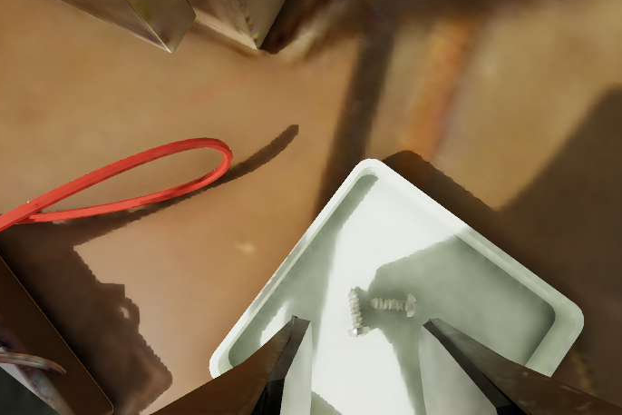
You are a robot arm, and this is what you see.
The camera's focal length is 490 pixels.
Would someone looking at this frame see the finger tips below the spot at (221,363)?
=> no
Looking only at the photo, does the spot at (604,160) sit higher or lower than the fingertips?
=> higher
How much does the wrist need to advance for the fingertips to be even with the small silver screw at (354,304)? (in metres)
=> about 0.020 m
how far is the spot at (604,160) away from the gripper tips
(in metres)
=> about 0.102 m
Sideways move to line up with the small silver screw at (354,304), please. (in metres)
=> 0.001 m to the left
